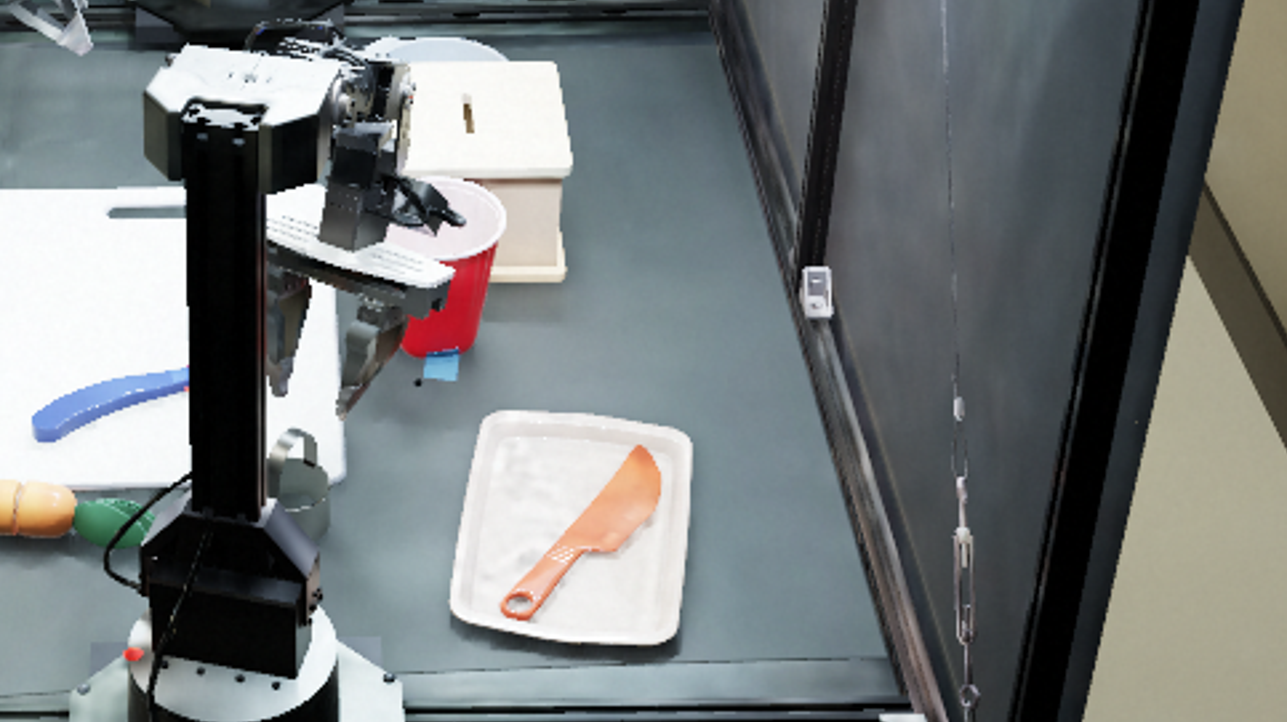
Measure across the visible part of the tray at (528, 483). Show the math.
True size ≈ 15.1 cm
Opposite edges: (464, 514), (686, 542)
Size in pixels = √((686 − 464)² + (542 − 514)²) = 224 px
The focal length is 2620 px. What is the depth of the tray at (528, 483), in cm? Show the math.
Depth = focal length × true size / size in pixels = 2620 × 15.1 / 224 = 176.6 cm
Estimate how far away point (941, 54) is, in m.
1.625
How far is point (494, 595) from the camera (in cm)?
173.7
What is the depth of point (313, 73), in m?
1.404
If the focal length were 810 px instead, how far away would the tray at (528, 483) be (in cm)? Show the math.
Depth = focal length × true size / size in pixels = 810 × 15.1 / 224 = 54.6 cm
